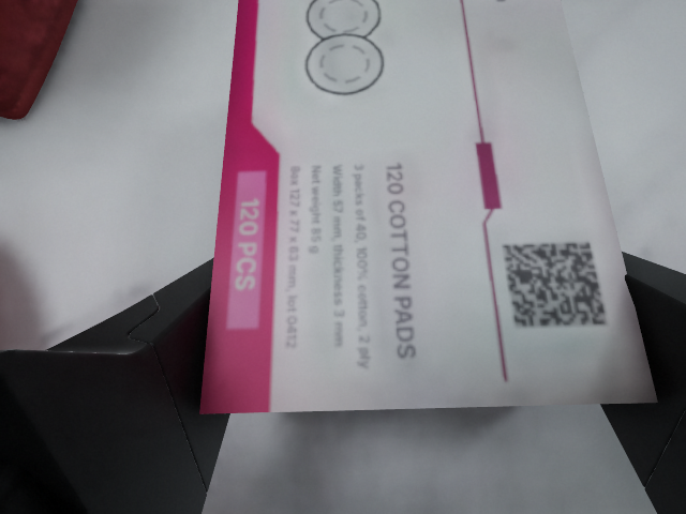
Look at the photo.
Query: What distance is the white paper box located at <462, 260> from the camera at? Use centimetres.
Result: 7.9cm.
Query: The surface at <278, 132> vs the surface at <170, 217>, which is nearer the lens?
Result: The surface at <278, 132>.
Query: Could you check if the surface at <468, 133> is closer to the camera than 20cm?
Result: Yep.
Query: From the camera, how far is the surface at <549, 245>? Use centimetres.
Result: 8.0cm.
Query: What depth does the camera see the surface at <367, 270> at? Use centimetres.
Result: 7.9cm.
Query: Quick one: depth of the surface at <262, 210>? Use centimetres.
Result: 8.4cm.
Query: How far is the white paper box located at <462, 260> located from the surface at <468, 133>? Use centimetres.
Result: 2.8cm.
